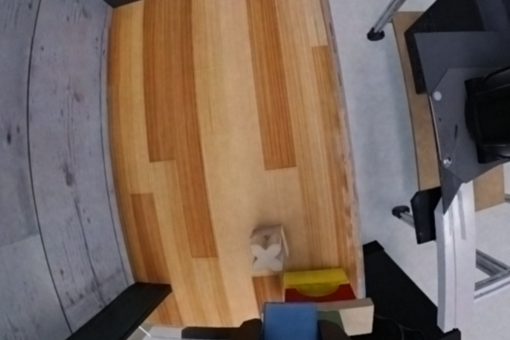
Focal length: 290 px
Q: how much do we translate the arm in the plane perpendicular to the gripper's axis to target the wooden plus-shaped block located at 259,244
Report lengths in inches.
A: Left by 0.9 inches, then up by 1.3 inches
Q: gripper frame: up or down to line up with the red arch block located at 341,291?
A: Down
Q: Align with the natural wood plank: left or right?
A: Right
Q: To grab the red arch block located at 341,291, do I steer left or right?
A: Right
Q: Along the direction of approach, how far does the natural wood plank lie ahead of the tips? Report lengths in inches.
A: ~2.2 inches
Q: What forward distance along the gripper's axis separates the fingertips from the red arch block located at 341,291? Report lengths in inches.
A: ~3.4 inches
